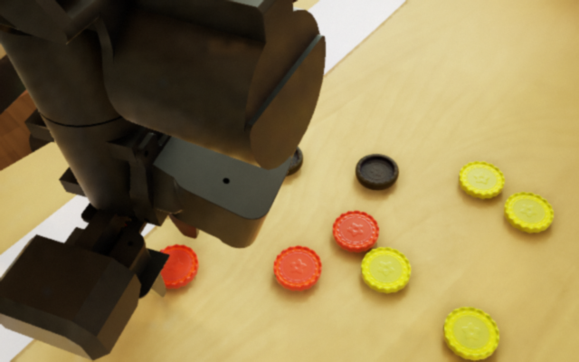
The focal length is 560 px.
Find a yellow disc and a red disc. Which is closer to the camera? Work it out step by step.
Yellow disc: at (477, 333), depth ≈ 33.2 cm
Red disc: at (350, 229), depth ≈ 38.5 cm
Depths: 33.2 < 38.5
Answer: yellow disc
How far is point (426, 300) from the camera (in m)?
0.353
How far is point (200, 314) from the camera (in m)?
0.357
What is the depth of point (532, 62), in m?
0.494
